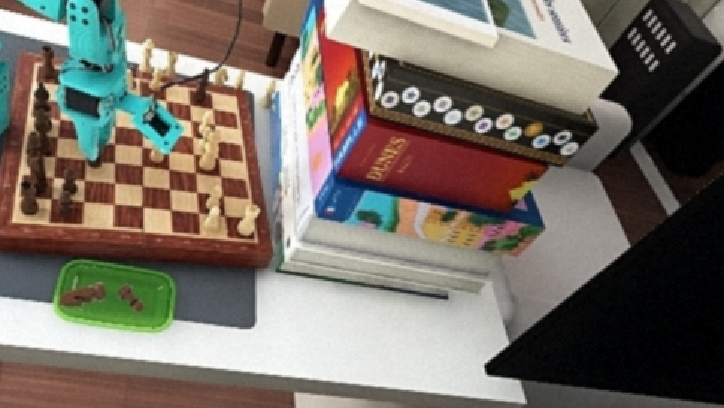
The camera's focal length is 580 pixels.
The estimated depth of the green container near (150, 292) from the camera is 561 mm.
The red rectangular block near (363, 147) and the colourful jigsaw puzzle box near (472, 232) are 166 mm apart.
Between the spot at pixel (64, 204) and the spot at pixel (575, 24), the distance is 501 mm.
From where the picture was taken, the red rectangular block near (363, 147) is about 535 mm away.
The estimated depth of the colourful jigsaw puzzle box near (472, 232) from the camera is 626 mm.
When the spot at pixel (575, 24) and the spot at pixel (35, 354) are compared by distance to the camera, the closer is the spot at pixel (35, 354).
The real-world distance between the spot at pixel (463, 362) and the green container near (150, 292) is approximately 365 mm.
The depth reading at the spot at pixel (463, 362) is 677 mm.
